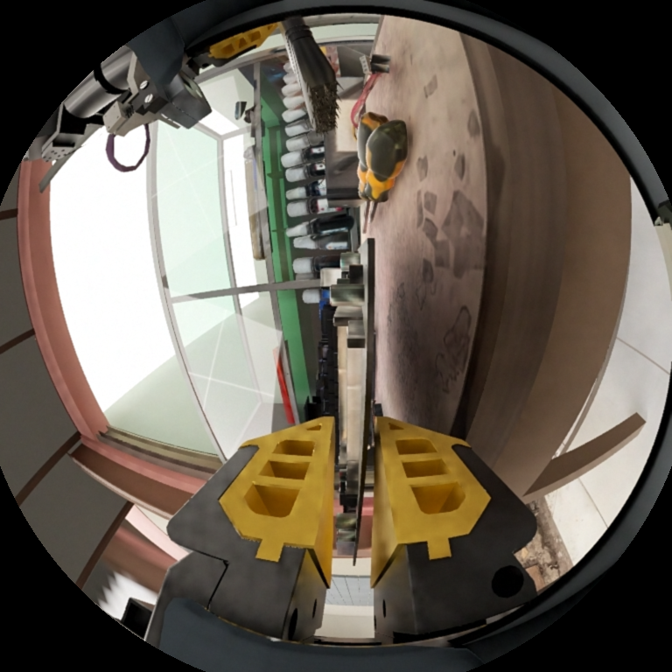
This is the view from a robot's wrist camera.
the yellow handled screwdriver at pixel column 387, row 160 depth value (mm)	140
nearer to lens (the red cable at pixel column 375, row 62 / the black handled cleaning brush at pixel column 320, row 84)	black handled cleaning brush
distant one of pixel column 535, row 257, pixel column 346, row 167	pixel column 346, row 167
